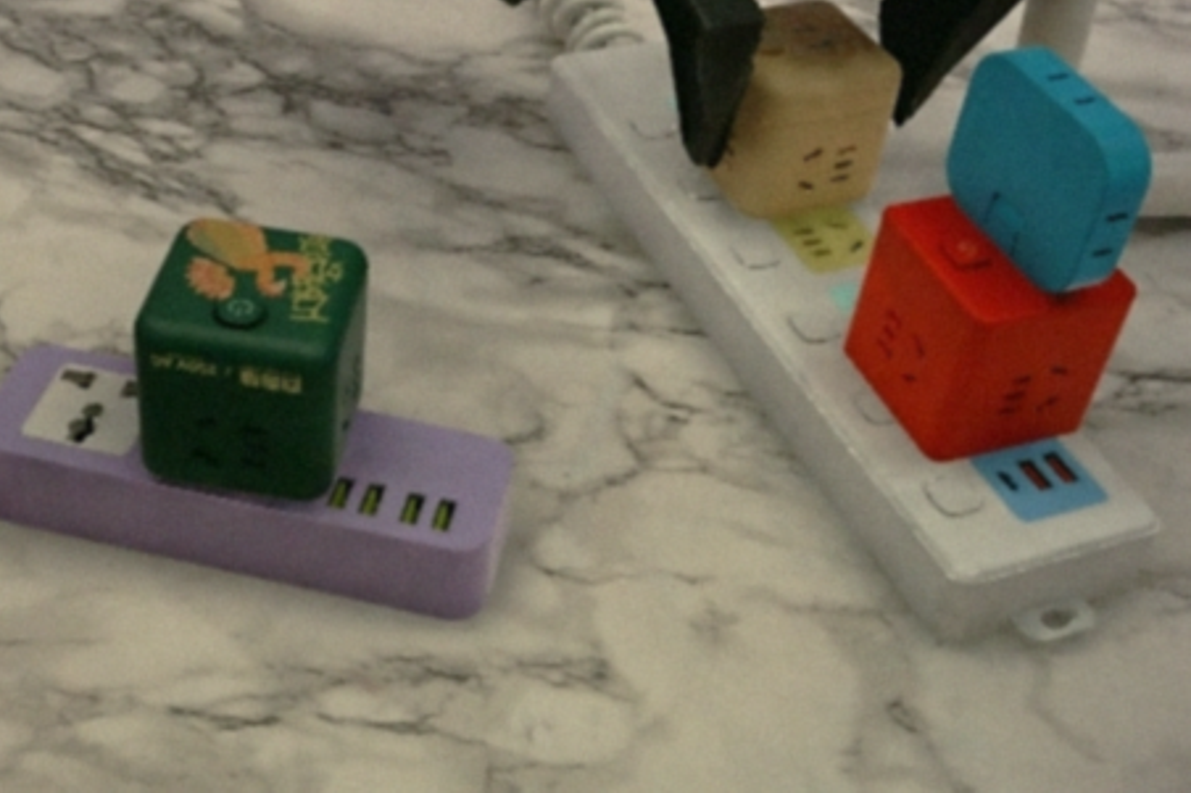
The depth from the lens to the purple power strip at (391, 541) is 503 mm.
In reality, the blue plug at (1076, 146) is 67 mm wide.
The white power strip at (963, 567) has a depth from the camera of 513 mm.
